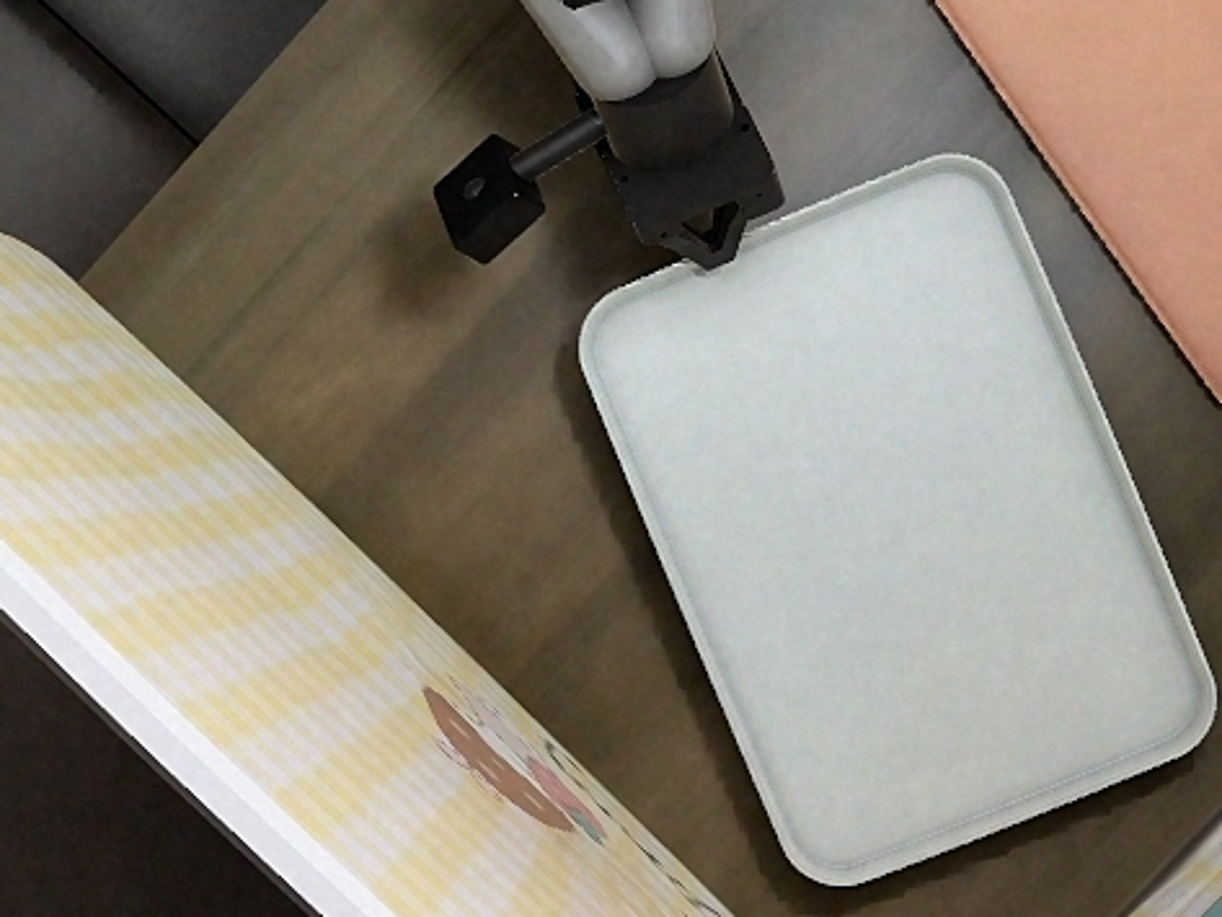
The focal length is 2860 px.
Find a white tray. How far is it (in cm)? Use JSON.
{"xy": [962, 621], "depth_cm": 135.6}
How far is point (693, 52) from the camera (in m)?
1.213
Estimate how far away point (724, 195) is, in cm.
123.8
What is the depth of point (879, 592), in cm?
135.9
